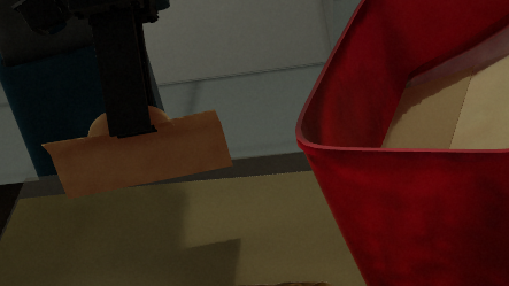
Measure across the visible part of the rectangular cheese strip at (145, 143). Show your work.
Real size ≈ 10.2 cm
Edge pixels: (53, 162), (222, 128)
Apparent size = sqrt((222 - 53)^2 + (162 - 128)^2) = 172 px
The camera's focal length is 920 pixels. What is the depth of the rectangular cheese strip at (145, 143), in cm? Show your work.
Distance = focal length * real size / apparent size = 920 * 10.2 / 172 = 54.6 cm
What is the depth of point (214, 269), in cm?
52.2
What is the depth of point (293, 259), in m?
0.516
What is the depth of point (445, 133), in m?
0.466
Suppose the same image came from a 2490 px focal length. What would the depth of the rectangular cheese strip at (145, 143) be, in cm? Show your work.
Distance = focal length * real size / apparent size = 2490 * 10.2 / 172 = 147.7 cm
